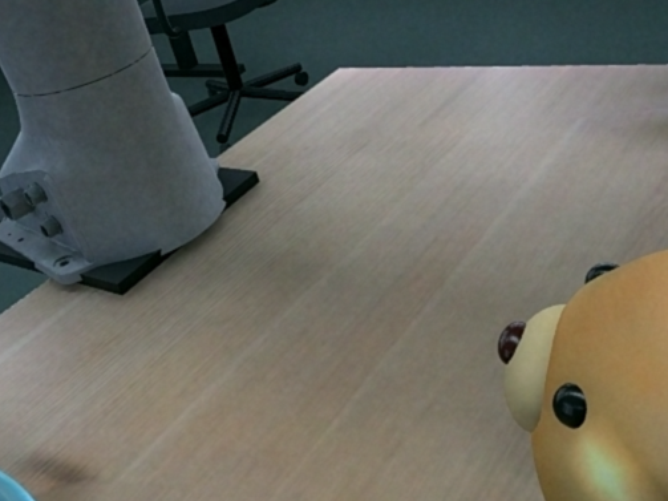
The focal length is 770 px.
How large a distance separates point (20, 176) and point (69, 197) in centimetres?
7.0

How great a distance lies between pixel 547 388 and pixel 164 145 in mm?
465

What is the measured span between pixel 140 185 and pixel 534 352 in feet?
1.49

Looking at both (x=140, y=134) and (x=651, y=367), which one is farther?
(x=140, y=134)

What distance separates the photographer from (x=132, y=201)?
58.3 centimetres

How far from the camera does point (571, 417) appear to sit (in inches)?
6.30

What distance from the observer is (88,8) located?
520 millimetres

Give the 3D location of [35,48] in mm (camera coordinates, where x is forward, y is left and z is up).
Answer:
(521, 204, 138)

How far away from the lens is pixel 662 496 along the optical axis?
146 millimetres

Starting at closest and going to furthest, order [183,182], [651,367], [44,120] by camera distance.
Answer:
[651,367] < [44,120] < [183,182]

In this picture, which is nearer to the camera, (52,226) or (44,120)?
(44,120)

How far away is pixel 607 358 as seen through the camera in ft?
0.52

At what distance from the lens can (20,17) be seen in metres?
0.51

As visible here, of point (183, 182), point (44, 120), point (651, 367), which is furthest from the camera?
point (183, 182)

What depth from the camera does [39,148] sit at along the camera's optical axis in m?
0.58

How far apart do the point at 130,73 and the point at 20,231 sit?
0.21 metres

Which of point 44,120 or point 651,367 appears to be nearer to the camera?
point 651,367

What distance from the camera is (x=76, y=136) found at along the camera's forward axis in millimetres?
556

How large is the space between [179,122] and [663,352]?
510 millimetres

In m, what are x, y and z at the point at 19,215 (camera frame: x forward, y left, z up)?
(0.621, 0.256, 0.028)

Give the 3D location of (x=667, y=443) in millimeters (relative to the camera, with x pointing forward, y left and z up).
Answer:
(145, -61, -35)

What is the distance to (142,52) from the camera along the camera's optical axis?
0.56m

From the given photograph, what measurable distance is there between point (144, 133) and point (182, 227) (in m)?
0.08
